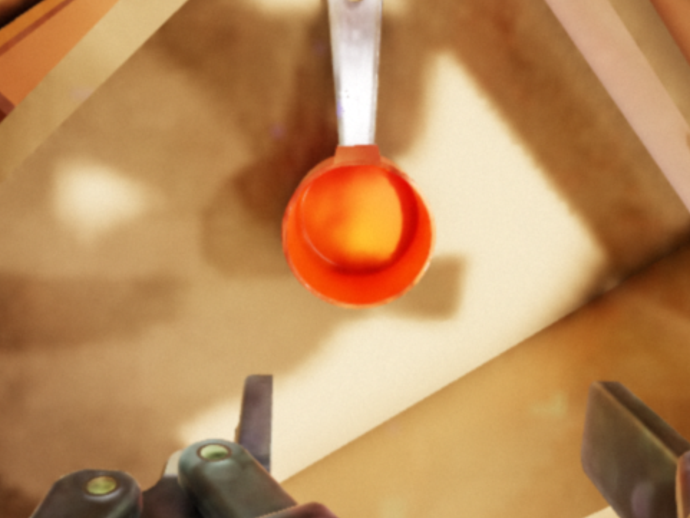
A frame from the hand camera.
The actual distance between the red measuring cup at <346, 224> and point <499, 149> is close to 6.5 cm.
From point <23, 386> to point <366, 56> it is 22.7 cm.
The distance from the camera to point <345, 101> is 23.1 cm.
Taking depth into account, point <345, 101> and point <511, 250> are 10.7 cm apart.
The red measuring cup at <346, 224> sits 27.5 cm from the camera.
